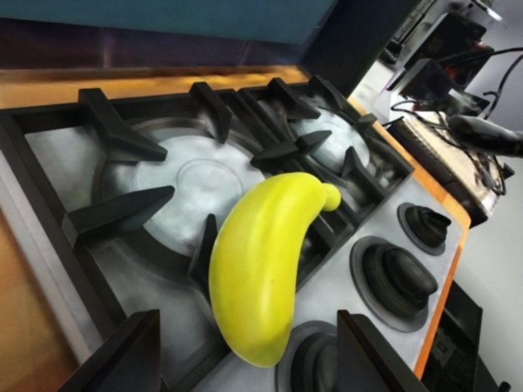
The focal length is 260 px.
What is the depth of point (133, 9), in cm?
13.6
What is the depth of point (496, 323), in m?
1.170
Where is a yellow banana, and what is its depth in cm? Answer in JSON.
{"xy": [265, 298], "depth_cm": 7.2}
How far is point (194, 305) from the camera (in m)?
0.109
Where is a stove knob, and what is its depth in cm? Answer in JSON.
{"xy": [403, 293], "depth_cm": 14.5}
